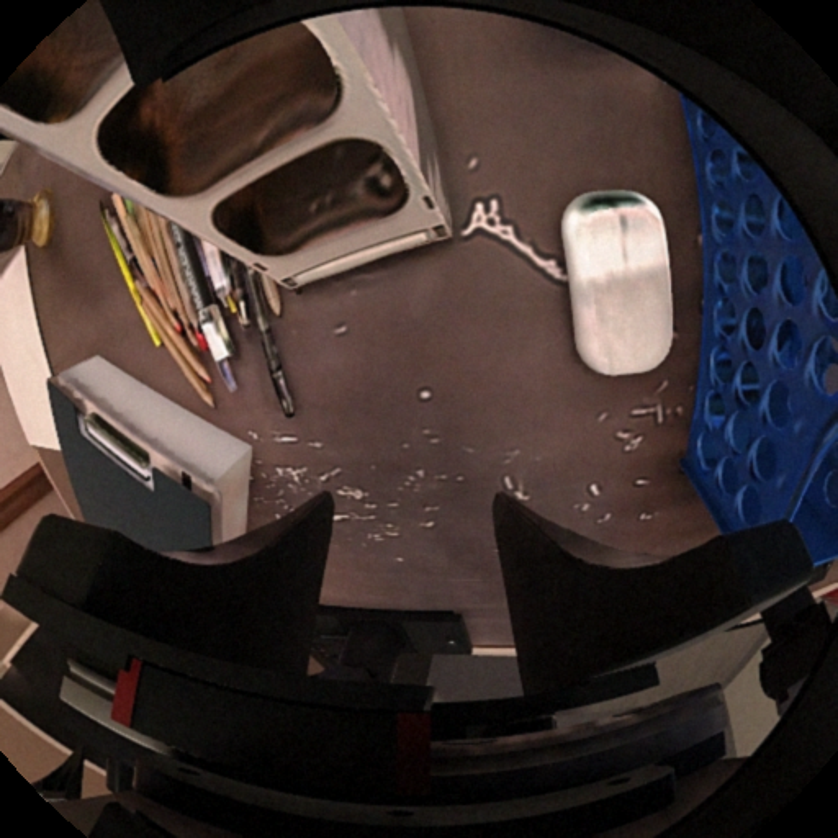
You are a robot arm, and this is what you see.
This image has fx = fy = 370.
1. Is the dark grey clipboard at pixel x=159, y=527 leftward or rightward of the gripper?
left
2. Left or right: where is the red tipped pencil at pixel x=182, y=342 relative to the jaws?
left
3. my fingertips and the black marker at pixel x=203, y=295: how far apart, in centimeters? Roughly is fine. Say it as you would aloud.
twenty-one centimetres
